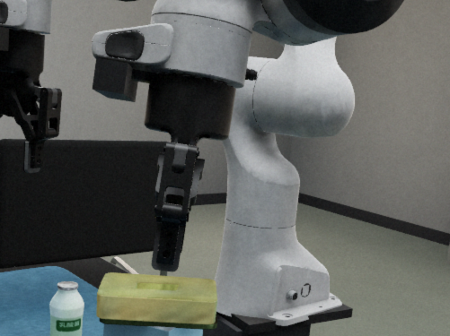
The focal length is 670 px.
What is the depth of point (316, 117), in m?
0.932
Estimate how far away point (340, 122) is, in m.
0.948
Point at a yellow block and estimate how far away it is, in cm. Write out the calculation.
Location: (180, 300)
Edge pixels: (97, 297), (217, 304)
Span in the image = √((217 − 97)² + (304 − 297)²) = 120 px
Physical span ≈ 10.7 cm
Distance = focal length × physical span ÷ span in the image = 670 × 10.7 ÷ 120 = 59.7 cm
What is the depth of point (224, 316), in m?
1.029
